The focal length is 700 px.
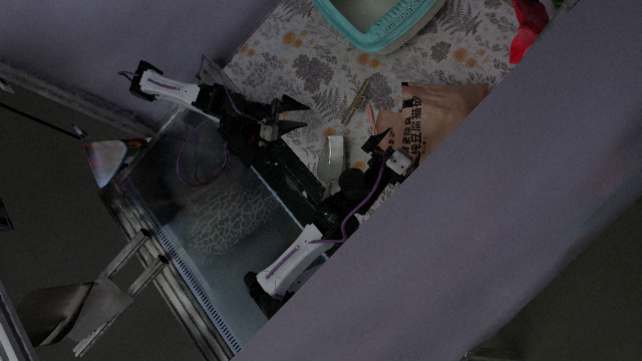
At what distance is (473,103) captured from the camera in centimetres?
178.7

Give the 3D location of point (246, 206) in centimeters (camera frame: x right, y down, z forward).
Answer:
(-22.4, 7.7, 209.6)

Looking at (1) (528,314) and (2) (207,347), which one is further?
(1) (528,314)

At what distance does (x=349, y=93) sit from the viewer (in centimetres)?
203.0

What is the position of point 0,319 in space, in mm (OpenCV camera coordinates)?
(-476, 206, 1040)

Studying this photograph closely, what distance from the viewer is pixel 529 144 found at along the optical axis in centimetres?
101.4

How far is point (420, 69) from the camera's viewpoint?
194.2 centimetres

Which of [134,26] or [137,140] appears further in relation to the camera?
[137,140]

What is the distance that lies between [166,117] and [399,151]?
44.58 inches

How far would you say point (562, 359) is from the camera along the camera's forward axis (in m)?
2.302

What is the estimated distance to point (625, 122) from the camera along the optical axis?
1213 millimetres

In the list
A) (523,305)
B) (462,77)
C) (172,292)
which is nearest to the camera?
(523,305)

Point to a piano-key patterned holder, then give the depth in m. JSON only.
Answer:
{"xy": [361, 102], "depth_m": 1.979}

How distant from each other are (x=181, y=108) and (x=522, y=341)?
139.1 centimetres

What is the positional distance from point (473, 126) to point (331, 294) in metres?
0.296

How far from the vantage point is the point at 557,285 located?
93.12 inches

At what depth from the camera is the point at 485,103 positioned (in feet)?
2.751

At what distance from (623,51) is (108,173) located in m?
1.756

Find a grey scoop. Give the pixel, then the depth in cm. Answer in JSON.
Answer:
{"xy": [329, 158], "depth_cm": 200.2}
